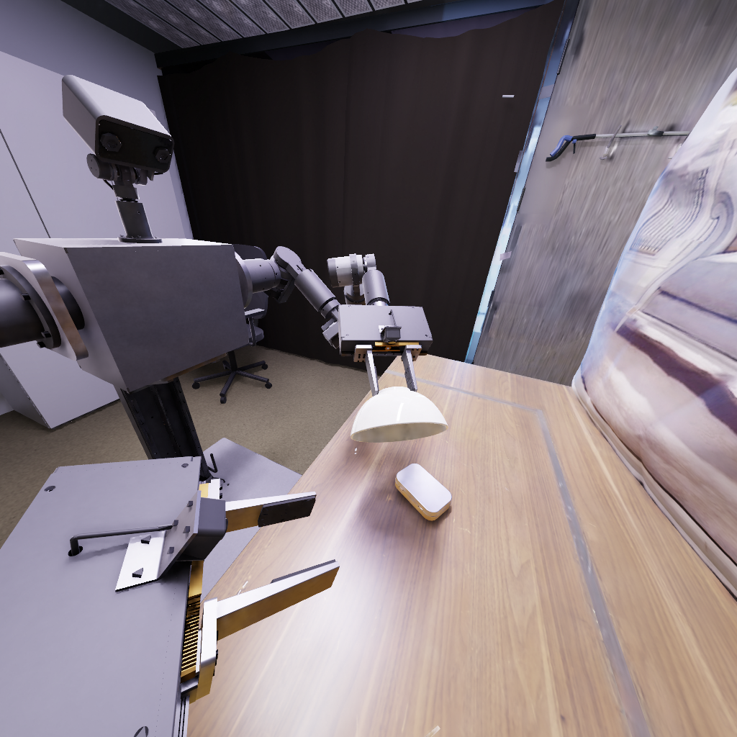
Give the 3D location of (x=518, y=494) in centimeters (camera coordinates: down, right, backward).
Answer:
(23.5, 28.1, -48.3)

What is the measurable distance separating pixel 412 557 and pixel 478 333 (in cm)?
200.1

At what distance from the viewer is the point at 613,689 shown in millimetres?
277

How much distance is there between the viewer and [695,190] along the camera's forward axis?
601 mm

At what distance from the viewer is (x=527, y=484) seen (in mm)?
504

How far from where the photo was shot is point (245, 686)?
26.2 centimetres

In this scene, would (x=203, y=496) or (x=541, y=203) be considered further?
(x=541, y=203)

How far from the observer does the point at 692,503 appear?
404 millimetres

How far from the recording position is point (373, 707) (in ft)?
0.841

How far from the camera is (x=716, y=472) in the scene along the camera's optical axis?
1.174 feet

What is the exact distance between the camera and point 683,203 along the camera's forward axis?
0.622 metres

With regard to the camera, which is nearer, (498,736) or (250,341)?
(498,736)

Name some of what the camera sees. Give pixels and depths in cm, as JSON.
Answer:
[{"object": "white bowl", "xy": [382, 423], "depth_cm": 31.8}, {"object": "flat grey box", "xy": [423, 492], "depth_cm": 44.6}]

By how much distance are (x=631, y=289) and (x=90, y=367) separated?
50.78 inches

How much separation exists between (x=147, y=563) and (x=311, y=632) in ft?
0.857

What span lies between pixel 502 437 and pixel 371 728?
0.520 m

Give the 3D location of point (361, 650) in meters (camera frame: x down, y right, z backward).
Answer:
(0.317, -0.008, -0.290)

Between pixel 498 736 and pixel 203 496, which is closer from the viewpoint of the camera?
pixel 203 496
